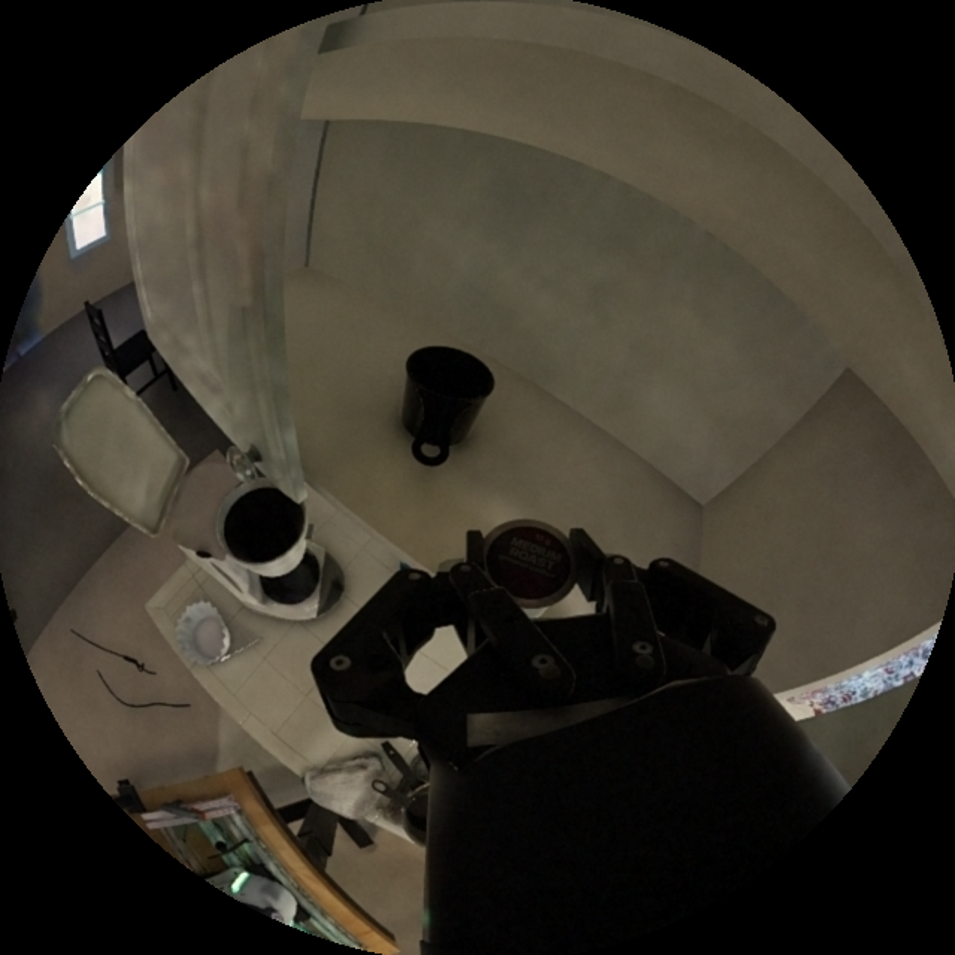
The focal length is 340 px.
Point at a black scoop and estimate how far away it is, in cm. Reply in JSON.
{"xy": [433, 385], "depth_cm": 32.4}
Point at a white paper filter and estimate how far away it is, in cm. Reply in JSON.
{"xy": [208, 625], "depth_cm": 48.9}
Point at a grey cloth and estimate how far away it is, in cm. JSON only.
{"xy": [337, 781], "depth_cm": 39.2}
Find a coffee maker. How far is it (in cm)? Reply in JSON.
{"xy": [269, 531], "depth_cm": 44.6}
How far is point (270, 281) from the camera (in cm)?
10.7
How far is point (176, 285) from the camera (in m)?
0.139
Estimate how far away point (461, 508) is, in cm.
26.9
